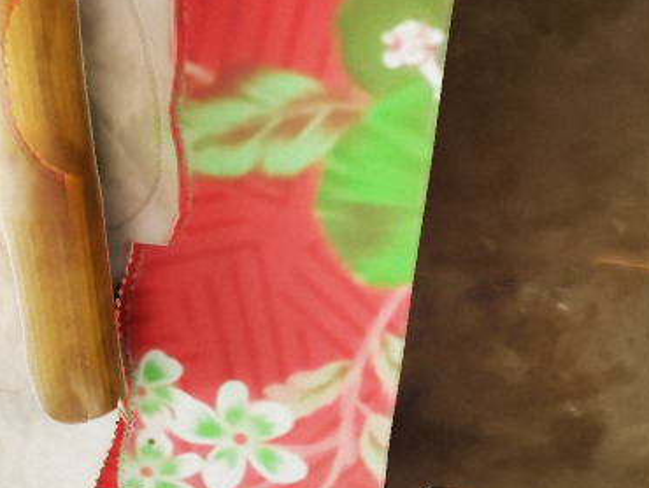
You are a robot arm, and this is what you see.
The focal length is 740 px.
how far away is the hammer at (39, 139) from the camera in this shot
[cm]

Approx. 17.4 cm

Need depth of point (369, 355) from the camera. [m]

Approx. 0.217 m

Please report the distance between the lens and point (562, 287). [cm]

Approx. 55.7 cm

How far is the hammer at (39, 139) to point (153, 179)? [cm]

Approx. 3.3 cm

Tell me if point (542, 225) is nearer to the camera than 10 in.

No

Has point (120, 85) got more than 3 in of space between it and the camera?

Yes

